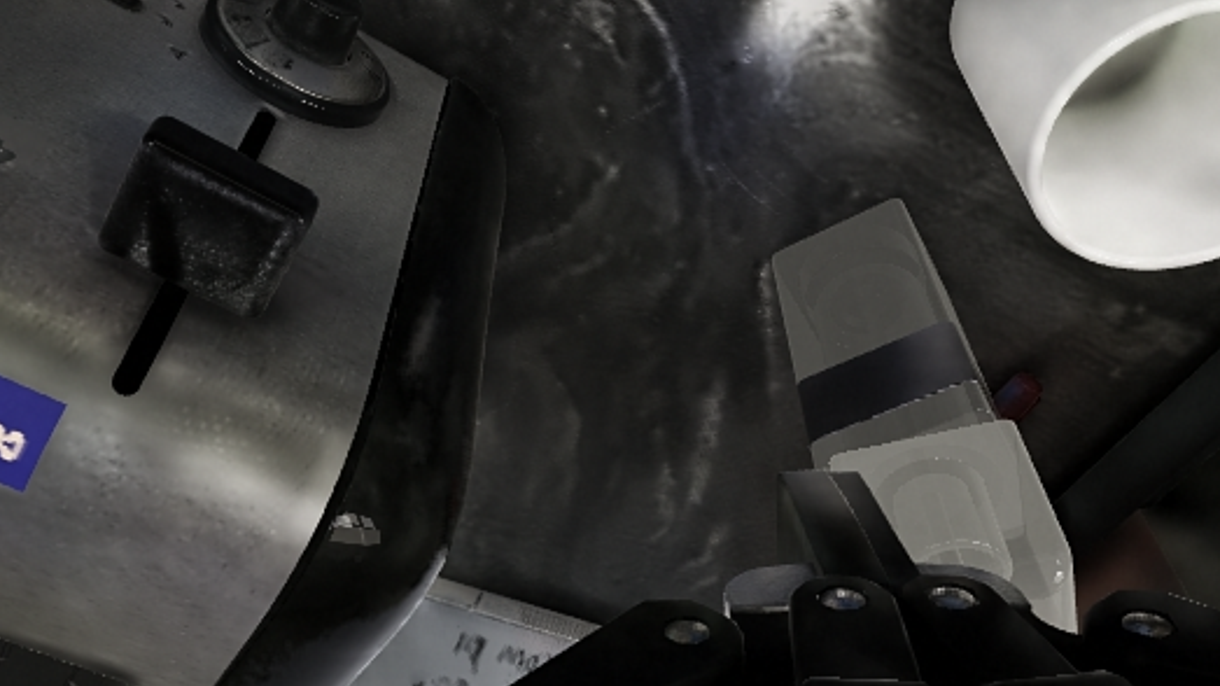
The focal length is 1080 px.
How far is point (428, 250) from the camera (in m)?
0.254
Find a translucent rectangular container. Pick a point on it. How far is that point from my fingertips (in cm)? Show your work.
Where the fingertips would meet: pixel (816, 529), depth: about 16.6 cm
Translucent rectangular container: pixel (859, 355), depth: about 30.6 cm
Forward = object depth - fingertip depth = 30.6 - 16.6 = 14.0 cm
Right of the fingertips: about 4.9 cm
Down from the fingertips: about -2.2 cm
Straight-line distance = sqrt(forward^2 + right^2 + down^2) = sqrt(14.0^2 + 4.9^2 + (-2.2)^2) = 15.0 cm
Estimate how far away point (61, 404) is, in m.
0.181
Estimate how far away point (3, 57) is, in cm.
21.9
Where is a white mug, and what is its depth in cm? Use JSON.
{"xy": [1109, 141], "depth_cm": 30.6}
